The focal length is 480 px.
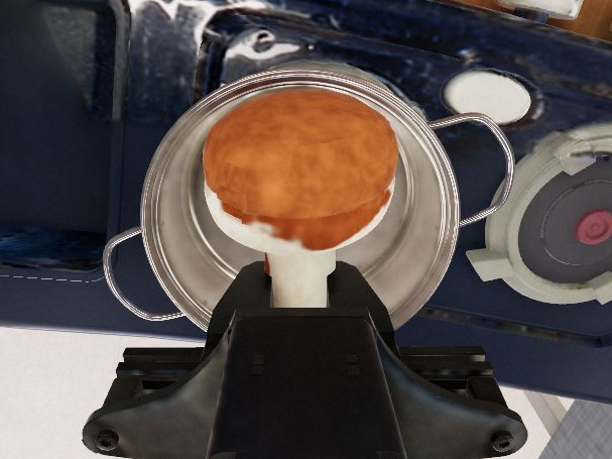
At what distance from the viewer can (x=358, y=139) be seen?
0.118m

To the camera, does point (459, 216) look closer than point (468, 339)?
Yes

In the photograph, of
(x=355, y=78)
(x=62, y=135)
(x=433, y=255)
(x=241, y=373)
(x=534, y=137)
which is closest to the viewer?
(x=241, y=373)

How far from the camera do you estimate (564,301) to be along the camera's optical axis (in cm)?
21.3

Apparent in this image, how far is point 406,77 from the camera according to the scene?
0.580ft

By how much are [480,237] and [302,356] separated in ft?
0.467

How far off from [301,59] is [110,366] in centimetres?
112.7

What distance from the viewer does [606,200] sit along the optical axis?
0.191 meters

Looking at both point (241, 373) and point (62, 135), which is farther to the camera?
point (62, 135)

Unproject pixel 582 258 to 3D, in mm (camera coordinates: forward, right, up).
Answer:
(202, 115, -12)

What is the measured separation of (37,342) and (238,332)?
1.192 meters

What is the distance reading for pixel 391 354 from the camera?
10.4 cm

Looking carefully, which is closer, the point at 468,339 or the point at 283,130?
the point at 283,130

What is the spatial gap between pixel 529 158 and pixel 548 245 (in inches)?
1.53

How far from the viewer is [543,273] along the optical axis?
20.7 centimetres

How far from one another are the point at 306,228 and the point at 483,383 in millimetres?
60

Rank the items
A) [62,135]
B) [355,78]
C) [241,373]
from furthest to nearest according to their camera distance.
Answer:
[62,135] → [355,78] → [241,373]

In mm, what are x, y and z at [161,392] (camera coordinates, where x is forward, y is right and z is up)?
(107, -32, -36)

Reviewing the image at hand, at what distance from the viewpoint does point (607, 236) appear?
19.6 cm

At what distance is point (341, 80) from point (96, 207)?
0.144 m

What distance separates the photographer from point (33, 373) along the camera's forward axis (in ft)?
3.707

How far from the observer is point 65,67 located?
0.197 metres

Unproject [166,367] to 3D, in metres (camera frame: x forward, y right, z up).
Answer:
(0.125, -0.036, -0.036)
